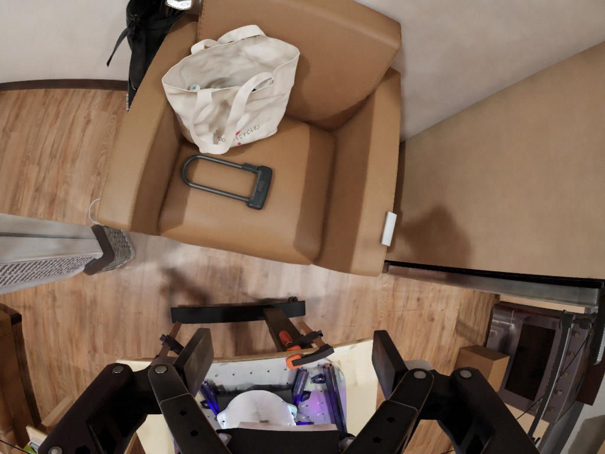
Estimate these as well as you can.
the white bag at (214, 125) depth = 70.0 centimeters.
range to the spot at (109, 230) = 91.2 centimeters.
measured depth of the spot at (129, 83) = 77.1 centimeters.
